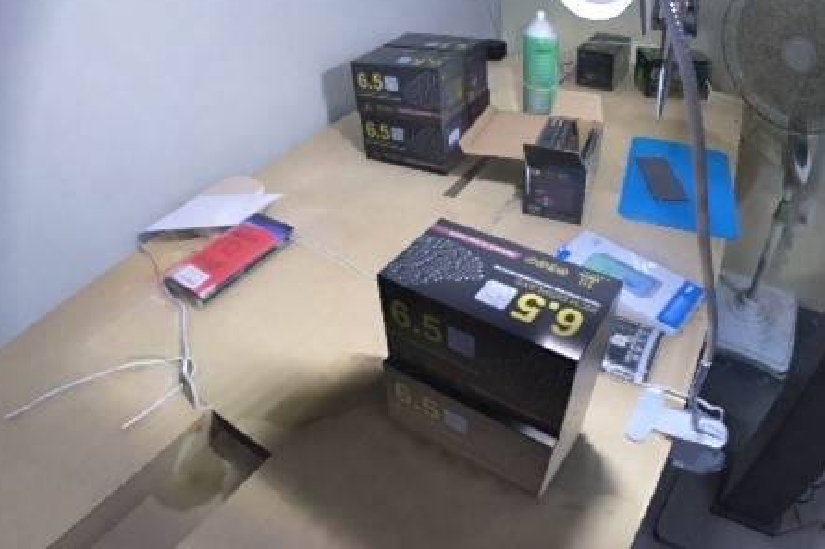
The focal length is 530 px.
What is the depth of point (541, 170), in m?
0.736
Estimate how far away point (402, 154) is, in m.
0.944
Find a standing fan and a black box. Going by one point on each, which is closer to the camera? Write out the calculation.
Standing fan: at (814, 67), depth: about 85.5 cm
Black box: at (550, 326), depth: about 34.8 cm
Depths: 34.8 < 85.5
Closer: black box
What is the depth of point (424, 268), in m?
0.416
